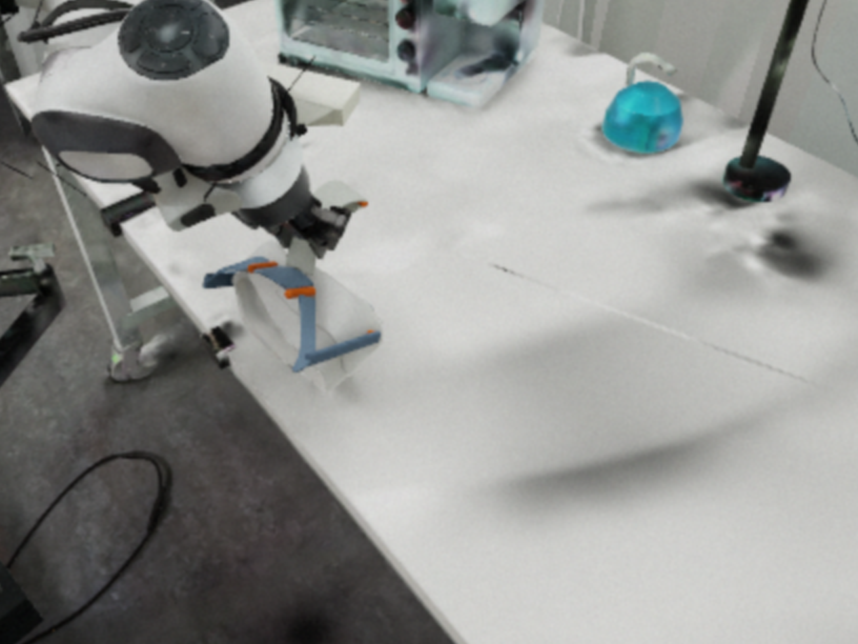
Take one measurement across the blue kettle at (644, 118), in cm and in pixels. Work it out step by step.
True size: about 13.5 cm
Opposite edges: (628, 151), (671, 65)
Apparent size = sqrt((671 - 628)^2 + (151 - 65)^2) = 96 px
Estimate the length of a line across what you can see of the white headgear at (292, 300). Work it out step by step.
True size: about 17.2 cm
Opposite edges: (248, 258), (361, 365)
Apparent size = sqrt((361 - 248)^2 + (365 - 258)^2) = 156 px
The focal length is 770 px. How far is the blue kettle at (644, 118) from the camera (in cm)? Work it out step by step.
Depth = focal length * true size / apparent size = 770 * 13.5 / 96 = 108.3 cm
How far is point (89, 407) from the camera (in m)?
1.896
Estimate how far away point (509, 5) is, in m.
1.221
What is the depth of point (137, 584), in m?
1.550
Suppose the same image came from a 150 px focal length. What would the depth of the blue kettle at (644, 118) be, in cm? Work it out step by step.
Depth = focal length * true size / apparent size = 150 * 13.5 / 96 = 21.1 cm
